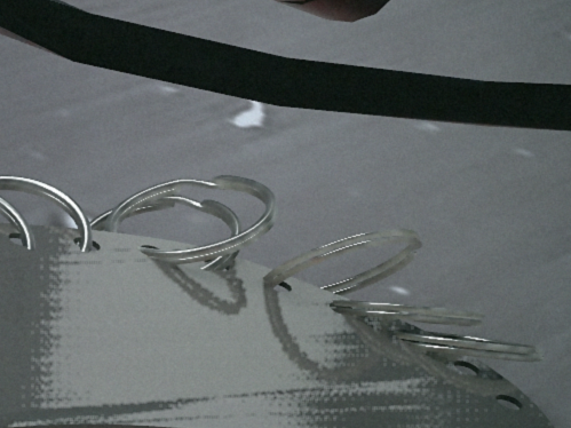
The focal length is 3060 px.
The distance from the camera to pixel 151,345 is 39.2 centimeters.
A string stretched from pixel 150,113 to pixel 73,351 would measure 12.4 centimeters.
The distance from pixel 192,147 to pixel 151,345 is 10.5 centimeters.
In terms of distance to the camera, between pixel 410,0 and pixel 150,113 the larger belongs to pixel 410,0.
Pixel 255,38 sits 55.6 centimeters from the camera.
